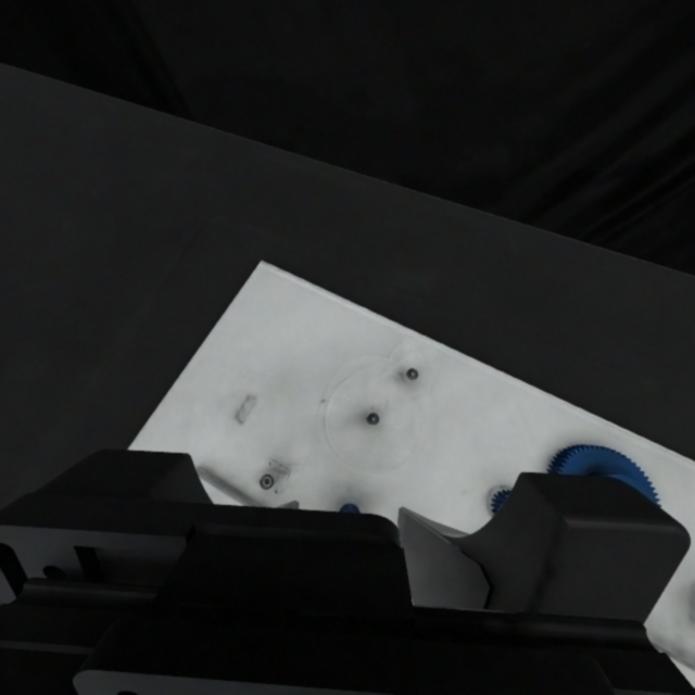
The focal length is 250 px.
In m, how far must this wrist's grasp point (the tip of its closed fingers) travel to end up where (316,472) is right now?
0.038

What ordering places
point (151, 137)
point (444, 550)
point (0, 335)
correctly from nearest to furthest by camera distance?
point (444, 550) → point (0, 335) → point (151, 137)

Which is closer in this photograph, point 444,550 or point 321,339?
point 444,550

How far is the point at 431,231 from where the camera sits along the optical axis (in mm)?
233

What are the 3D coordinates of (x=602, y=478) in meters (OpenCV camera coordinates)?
(0.047, 0.024, 0.047)

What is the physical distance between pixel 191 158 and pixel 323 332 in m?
0.244

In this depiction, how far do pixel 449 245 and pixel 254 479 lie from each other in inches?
9.65

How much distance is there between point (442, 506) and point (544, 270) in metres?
0.210

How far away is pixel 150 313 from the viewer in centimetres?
21.4

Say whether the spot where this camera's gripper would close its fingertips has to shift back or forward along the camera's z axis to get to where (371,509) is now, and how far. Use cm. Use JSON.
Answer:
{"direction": "forward", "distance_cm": 2.4}

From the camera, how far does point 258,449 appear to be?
0.177 metres

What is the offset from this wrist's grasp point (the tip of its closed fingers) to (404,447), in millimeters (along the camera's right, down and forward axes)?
(39, -22, 34)

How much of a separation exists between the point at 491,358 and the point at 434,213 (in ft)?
0.476

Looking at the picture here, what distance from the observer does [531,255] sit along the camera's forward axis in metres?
0.225

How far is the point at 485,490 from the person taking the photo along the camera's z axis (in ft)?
0.549

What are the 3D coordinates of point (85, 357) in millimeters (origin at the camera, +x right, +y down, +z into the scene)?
(-211, 8, 204)

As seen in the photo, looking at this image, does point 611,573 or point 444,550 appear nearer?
point 611,573

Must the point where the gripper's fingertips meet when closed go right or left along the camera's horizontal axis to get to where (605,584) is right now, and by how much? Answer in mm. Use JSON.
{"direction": "right", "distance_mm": 42}

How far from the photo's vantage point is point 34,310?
0.217 metres

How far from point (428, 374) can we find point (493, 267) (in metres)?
0.117

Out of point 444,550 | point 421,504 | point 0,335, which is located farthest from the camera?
point 0,335

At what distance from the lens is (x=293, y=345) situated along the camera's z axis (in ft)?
0.649

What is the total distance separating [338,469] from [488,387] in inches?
4.85

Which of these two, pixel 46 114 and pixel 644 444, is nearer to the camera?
pixel 644 444

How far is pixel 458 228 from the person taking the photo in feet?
0.768

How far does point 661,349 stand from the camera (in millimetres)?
199

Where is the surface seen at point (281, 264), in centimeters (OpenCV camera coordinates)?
(-5.9, -7.4, 22.6)
